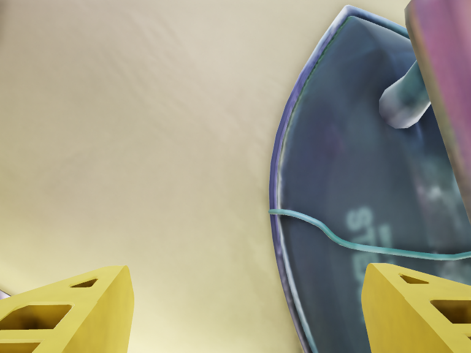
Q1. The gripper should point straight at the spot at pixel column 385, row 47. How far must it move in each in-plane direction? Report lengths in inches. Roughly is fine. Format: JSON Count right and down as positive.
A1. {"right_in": 3, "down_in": -1}

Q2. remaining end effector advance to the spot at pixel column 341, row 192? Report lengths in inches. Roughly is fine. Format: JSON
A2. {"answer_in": 4}

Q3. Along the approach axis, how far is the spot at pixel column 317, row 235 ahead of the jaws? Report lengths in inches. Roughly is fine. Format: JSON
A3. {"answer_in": 3}

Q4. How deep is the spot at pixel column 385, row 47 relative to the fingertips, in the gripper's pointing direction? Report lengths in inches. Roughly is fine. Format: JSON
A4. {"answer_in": 5}

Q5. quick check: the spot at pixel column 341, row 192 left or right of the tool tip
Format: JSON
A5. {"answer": "right"}

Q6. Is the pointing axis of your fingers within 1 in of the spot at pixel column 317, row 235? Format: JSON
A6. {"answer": false}

